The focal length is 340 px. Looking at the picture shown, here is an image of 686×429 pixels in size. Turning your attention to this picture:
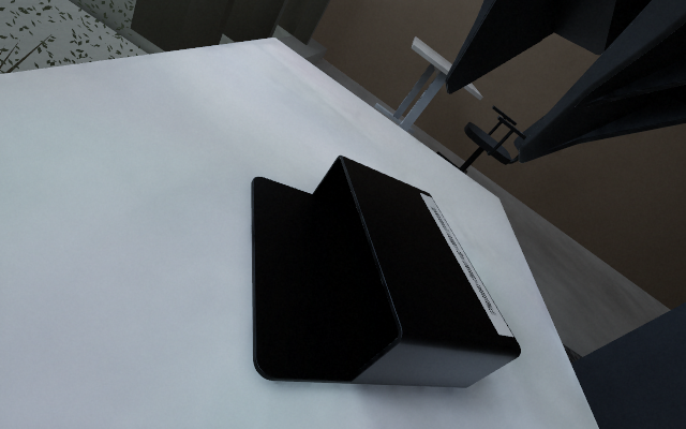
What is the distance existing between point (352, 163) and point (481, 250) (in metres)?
0.192

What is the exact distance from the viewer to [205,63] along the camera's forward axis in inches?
11.49

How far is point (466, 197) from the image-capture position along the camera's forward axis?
0.432m

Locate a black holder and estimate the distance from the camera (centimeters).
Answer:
(363, 309), 18.0 centimeters

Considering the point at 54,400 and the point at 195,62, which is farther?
the point at 195,62

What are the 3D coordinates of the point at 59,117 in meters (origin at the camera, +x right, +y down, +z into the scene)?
(-0.135, -0.046, 0.164)

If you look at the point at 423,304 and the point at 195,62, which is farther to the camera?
the point at 195,62

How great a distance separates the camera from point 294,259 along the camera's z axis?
17.9 cm

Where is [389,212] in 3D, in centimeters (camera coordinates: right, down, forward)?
(2.6, -0.1, 19.2)

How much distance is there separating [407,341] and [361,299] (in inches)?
2.23

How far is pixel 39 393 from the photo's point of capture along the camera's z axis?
0.303ft

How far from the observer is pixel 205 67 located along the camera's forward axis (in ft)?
0.944

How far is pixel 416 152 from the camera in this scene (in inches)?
17.74

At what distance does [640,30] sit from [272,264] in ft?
0.598

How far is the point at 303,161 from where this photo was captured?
265mm

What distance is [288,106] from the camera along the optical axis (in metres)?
0.326

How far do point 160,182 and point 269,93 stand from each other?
183mm

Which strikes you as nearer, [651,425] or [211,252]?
[211,252]
